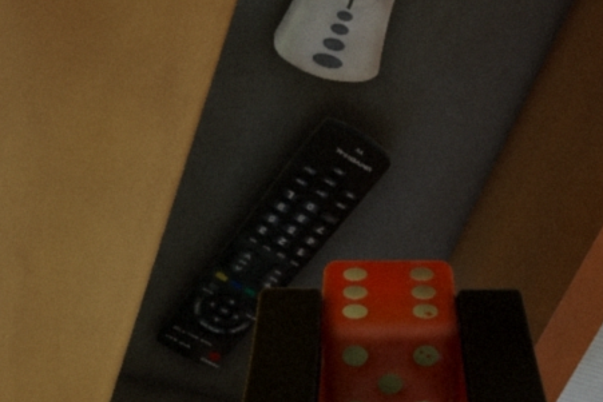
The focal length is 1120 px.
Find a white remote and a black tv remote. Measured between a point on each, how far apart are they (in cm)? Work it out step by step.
White remote: at (348, 46), depth ≈ 62.3 cm
Black tv remote: at (241, 271), depth ≈ 71.4 cm
Offset in the image plane ≈ 14.4 cm
Depth offset = 71.4 - 62.3 = 9.1 cm
Total distance = sqrt(offset in the image plane^2 + depth offset^2) = sqrt(14.4^2 + 9.1^2) = 17.0 cm
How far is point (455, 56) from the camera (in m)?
0.663
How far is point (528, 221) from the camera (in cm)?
62.2
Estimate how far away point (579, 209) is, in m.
0.559
